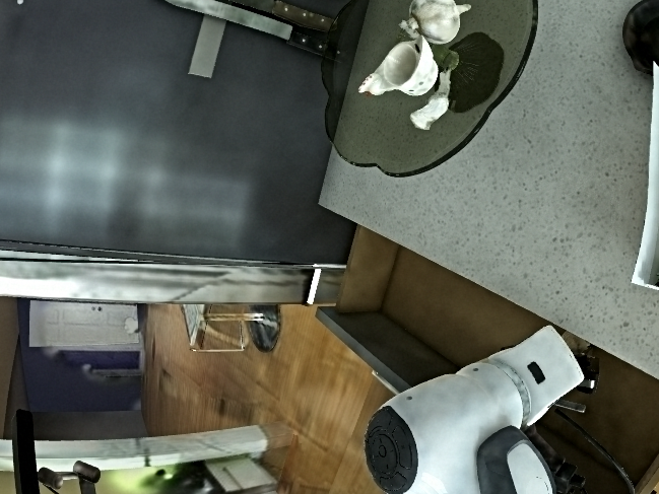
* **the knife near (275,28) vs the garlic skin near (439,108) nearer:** the garlic skin
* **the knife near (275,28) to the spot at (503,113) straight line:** 14 inches
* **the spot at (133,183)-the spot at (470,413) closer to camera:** the spot at (470,413)
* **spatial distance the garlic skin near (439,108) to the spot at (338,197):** 13 inches
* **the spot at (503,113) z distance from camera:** 16 inches
